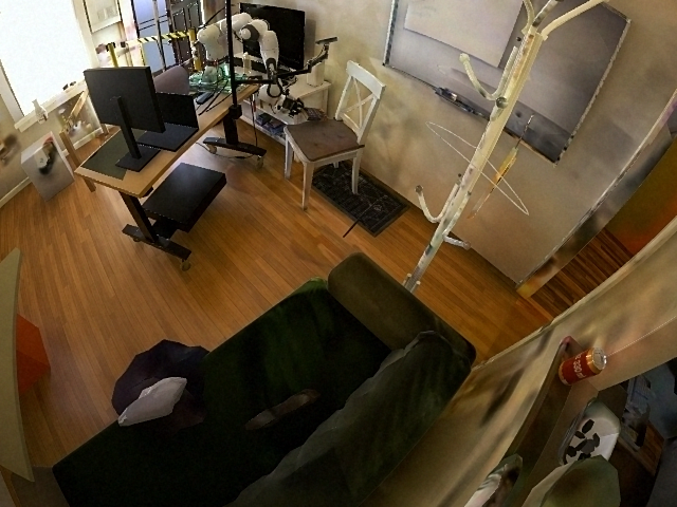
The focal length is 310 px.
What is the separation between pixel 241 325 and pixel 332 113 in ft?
5.874

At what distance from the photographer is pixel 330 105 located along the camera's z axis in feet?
7.583

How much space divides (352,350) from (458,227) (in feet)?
4.732

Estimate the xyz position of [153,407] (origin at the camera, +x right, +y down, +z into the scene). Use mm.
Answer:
(-550, 459, 721)

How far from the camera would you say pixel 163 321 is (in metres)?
1.602

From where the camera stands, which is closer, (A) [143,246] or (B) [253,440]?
(B) [253,440]

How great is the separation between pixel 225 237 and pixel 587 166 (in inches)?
88.18

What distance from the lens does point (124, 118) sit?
41.90 inches

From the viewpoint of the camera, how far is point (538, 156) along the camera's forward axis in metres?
1.383

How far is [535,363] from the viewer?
0.857 m

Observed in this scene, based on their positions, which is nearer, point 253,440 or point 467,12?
point 253,440

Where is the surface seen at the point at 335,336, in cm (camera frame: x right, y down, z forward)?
(-1.0, 30.7, 110.9)

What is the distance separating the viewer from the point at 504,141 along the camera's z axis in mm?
1493

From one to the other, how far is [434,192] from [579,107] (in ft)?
3.944

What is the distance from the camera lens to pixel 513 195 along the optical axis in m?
1.648

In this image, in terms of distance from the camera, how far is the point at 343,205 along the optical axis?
2261mm

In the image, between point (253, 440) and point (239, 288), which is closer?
point (253, 440)

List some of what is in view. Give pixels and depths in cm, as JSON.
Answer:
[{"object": "white chair", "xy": [354, 69], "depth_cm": 174.3}, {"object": "red can", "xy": [567, 372], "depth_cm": 54.3}, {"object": "computer monitor", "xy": [138, 98], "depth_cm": 98.1}, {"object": "seat cushion", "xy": [335, 134], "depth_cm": 194.3}]
